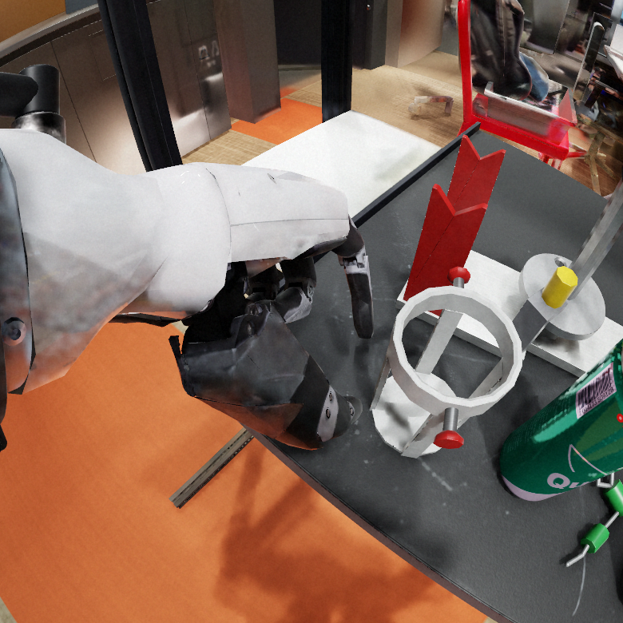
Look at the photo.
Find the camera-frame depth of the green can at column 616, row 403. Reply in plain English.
I'd estimate 111 millimetres.
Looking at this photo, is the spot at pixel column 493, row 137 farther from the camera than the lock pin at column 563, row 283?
yep
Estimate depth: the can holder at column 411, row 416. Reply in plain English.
About 233 millimetres.
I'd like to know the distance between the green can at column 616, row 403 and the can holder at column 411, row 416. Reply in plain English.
roughly 136 millimetres
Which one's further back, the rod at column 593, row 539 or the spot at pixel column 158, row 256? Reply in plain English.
My answer is the rod at column 593, row 539.
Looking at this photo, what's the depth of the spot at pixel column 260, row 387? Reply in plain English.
95 millimetres or so.
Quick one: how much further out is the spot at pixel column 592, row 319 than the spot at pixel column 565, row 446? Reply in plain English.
The spot at pixel column 592, row 319 is 77 millimetres farther back.
